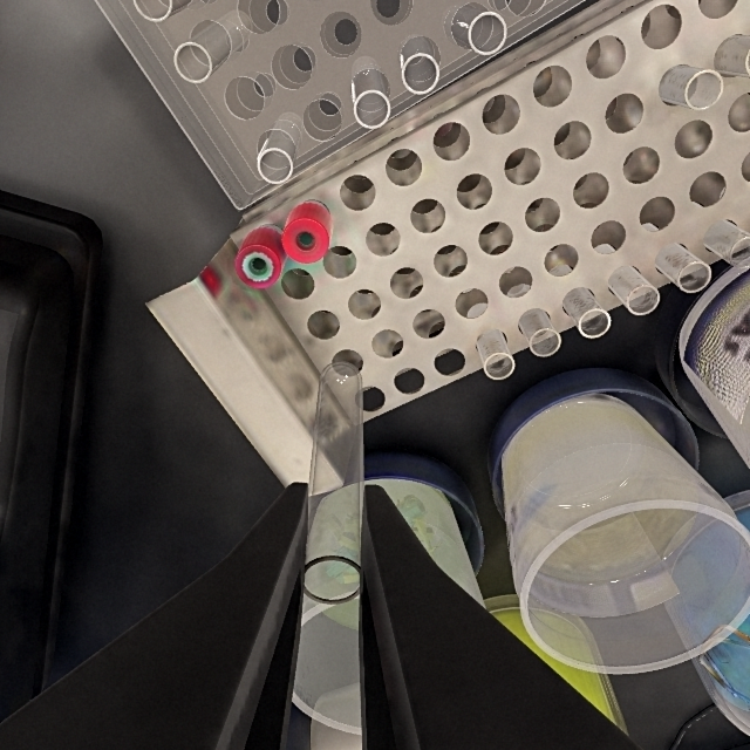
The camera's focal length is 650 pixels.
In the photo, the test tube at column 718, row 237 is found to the right of the gripper.
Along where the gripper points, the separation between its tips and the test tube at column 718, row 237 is 13.4 cm.
